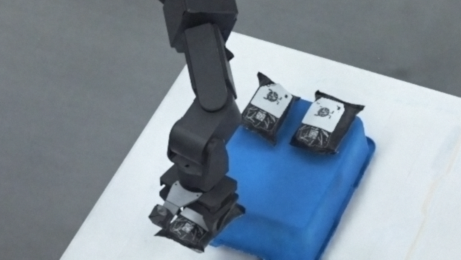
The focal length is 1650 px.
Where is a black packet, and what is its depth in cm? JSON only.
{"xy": [264, 119], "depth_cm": 269.1}
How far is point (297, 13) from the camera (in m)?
4.18
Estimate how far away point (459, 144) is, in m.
2.81
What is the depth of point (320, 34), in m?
4.12
